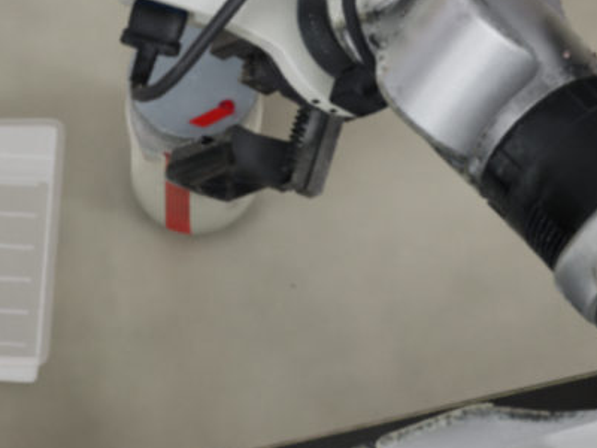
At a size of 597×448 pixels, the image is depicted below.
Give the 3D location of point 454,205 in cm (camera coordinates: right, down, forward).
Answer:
(6.2, -0.7, 166.7)

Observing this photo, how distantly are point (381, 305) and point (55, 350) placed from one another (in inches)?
5.12

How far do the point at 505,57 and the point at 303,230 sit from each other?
0.327 metres

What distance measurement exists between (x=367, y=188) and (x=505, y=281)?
67mm

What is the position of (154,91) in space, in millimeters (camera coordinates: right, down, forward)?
(-49, -45, 1424)

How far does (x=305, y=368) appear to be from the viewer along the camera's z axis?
5.396 ft

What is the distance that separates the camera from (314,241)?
5.452ft

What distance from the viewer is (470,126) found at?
4.458ft

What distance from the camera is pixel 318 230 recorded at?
166.3 centimetres

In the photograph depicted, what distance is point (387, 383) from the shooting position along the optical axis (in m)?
1.643

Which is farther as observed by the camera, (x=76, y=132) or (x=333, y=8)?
(x=76, y=132)

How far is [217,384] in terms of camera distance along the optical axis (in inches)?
64.64

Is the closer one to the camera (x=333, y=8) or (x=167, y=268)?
(x=333, y=8)

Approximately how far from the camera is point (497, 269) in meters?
1.659

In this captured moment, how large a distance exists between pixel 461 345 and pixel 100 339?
143 mm

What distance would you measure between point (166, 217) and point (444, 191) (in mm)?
113

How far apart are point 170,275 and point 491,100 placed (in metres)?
0.328

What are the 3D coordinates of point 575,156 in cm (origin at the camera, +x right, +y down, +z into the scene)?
(8.8, -2.2, 132.9)

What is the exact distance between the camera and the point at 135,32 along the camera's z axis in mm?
1448

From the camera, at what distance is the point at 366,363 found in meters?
1.646
